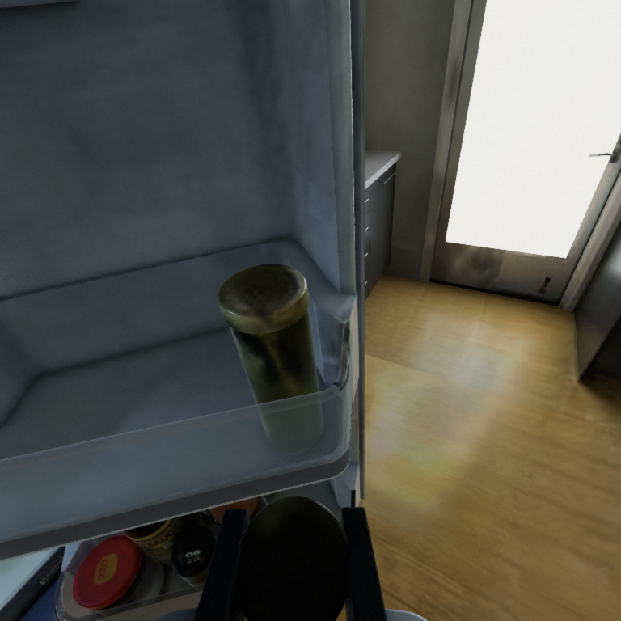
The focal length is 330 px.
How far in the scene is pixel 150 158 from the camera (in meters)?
0.274

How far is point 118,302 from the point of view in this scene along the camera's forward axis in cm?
33.6

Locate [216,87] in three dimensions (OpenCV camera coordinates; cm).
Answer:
(-7.4, -17.4, 25.8)

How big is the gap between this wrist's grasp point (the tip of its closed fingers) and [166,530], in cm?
36.4

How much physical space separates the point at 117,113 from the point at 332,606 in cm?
31.9

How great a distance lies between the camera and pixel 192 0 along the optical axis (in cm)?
22.7

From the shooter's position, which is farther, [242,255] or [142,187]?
[242,255]

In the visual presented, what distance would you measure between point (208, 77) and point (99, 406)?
0.305 meters

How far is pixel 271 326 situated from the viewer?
172mm

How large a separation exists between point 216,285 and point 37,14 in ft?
0.750

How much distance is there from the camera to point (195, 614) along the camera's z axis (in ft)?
0.243

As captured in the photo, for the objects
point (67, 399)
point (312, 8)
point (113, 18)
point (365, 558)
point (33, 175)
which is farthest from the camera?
point (67, 399)

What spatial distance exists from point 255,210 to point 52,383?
280 mm

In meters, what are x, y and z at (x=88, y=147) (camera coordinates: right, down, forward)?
(-0.174, -0.128, 0.259)

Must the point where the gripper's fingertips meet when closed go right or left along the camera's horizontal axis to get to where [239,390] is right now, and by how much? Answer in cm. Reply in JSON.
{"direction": "left", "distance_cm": 6.3}

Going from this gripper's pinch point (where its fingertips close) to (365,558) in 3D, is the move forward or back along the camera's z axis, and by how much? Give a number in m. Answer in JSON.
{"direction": "back", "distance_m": 0.019}

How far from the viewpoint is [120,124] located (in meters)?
0.256

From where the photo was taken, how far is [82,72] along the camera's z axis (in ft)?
0.764

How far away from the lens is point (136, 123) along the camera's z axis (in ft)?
0.846

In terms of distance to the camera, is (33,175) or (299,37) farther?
(33,175)

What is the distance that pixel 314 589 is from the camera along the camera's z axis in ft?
0.270

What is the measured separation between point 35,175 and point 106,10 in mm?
130

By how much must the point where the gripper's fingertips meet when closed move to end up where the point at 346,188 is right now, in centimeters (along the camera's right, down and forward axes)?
(2.7, -14.6, 10.4)

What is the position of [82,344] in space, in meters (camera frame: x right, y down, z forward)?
(-0.244, 0.037, 0.352)

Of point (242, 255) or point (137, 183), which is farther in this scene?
point (242, 255)

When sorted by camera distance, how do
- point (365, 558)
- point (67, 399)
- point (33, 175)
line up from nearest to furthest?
point (365, 558) → point (33, 175) → point (67, 399)

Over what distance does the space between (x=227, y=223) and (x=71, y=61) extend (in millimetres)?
154
